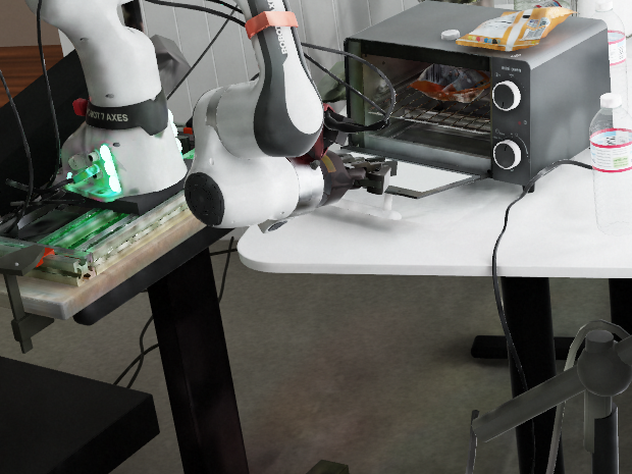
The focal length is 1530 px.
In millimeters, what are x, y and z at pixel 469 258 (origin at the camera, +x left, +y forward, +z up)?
(-210, 2102, -29)

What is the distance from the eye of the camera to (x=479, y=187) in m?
2.321

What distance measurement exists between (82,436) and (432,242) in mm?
975

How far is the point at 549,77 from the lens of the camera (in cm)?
222.6

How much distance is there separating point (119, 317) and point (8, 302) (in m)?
1.576

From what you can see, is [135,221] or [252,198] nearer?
[252,198]

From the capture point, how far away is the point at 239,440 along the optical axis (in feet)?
8.467

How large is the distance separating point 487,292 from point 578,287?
212 mm

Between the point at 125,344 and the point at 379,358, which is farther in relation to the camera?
the point at 125,344

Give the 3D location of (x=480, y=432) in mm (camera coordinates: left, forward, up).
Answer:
(-101, 941, -120)

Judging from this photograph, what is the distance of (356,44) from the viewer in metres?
2.413

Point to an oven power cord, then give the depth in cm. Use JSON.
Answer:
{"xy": [508, 333], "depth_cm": 207.2}

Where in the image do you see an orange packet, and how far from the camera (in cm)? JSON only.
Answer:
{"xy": [525, 22], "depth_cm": 224.7}

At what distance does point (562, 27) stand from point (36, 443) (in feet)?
4.105

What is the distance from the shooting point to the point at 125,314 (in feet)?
12.442

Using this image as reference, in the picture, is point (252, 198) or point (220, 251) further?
point (220, 251)

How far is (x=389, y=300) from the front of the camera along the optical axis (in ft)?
12.030

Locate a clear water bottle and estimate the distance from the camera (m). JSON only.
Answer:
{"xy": [621, 202], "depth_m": 2.071}

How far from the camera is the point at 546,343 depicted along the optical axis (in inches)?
88.98

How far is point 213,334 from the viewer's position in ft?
8.150
